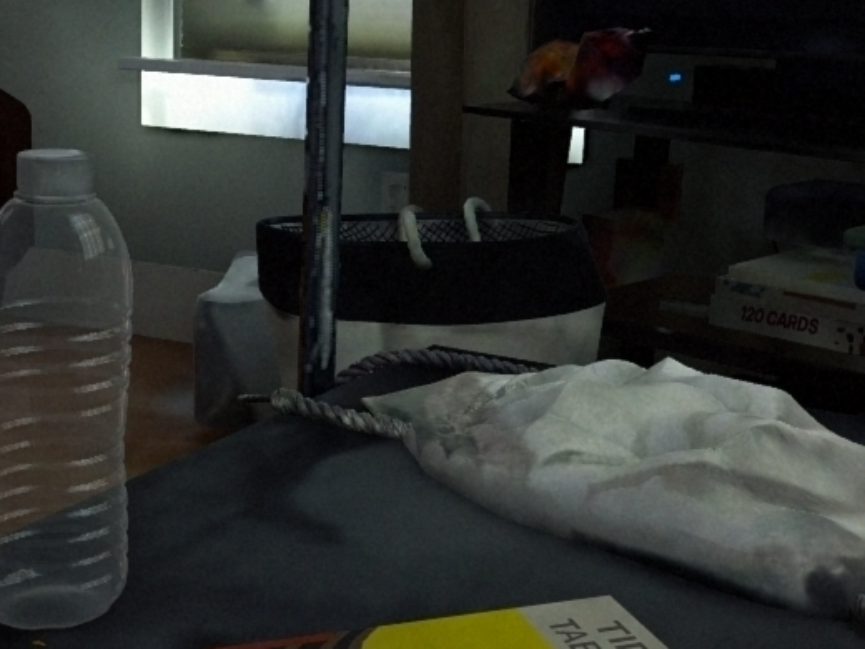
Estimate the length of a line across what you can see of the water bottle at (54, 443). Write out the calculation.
Physical size ≈ 17.4 cm
Opposite edges: (54, 203), (54, 628)
Size in pixels = 628 − 203 = 425 px
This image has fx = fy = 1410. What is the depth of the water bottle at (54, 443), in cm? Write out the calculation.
Distance = focal length × physical size ÷ size in pixels = 1410 × 17.4 ÷ 425 = 57.7 cm
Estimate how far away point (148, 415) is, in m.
2.314
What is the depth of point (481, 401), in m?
0.833
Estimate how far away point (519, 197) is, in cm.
202.3
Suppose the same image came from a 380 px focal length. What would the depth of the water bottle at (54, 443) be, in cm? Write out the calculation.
Distance = focal length × physical size ÷ size in pixels = 380 × 17.4 ÷ 425 = 15.6 cm
